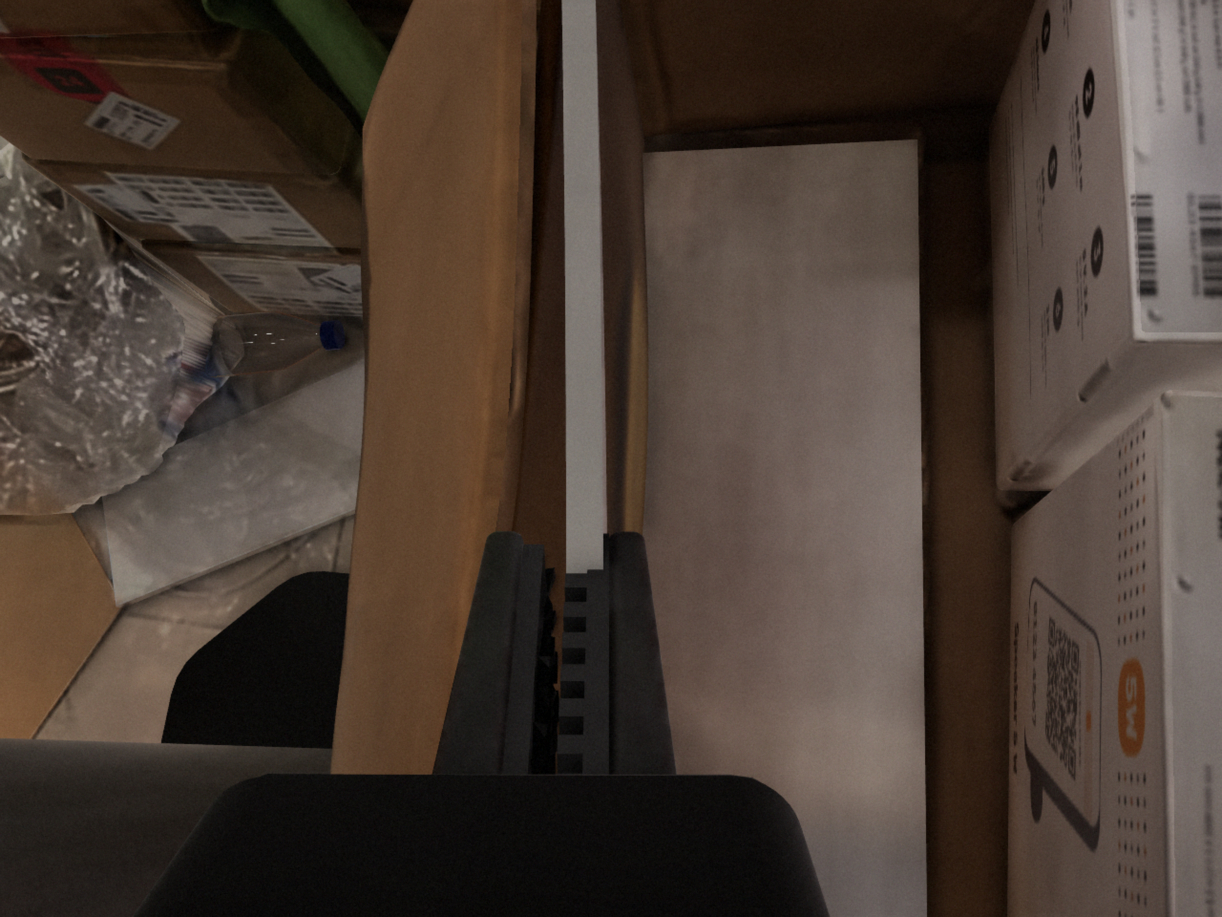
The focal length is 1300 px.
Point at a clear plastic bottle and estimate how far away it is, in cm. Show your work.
Location: (262, 330)
Endpoints: (211, 347), (319, 336)
Apparent span = sqrt((319 - 211)^2 + (347 - 336)^2) = 109 px
True span ≈ 11.5 cm
Distance = focal length * true span / apparent span = 1300 * 11.5 / 109 = 137.2 cm
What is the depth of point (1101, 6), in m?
0.288
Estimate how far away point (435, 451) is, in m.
0.293
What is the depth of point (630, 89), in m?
0.409
